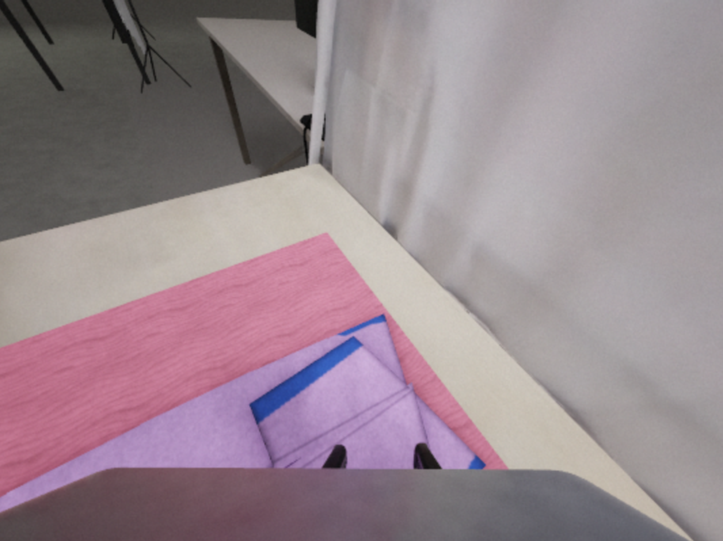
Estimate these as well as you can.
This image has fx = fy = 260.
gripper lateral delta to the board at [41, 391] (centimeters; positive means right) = -27.4
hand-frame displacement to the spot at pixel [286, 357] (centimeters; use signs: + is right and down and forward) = [-8.7, -1.2, 11.1]
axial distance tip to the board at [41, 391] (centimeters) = 7.5
